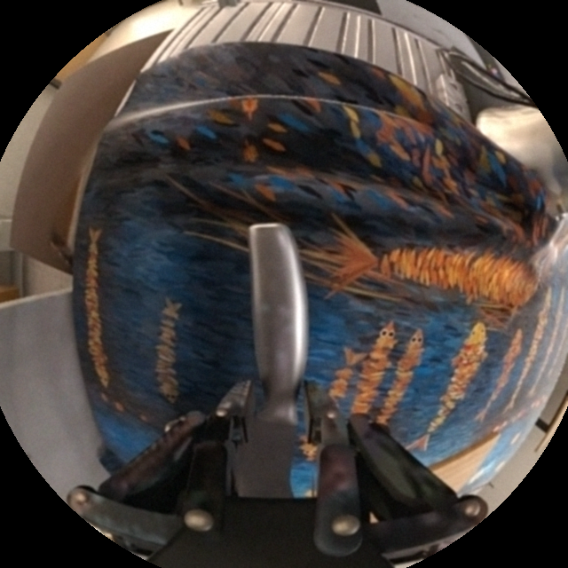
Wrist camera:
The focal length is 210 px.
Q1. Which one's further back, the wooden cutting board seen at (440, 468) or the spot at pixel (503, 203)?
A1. wooden cutting board seen at (440, 468)

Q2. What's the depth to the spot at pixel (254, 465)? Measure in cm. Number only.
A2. 13.1

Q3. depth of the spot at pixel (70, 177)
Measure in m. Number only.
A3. 0.208

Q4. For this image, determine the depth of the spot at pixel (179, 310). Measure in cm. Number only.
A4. 17.2

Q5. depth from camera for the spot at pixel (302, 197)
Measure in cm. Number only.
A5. 14.2

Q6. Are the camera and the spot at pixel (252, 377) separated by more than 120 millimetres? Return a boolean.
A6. True

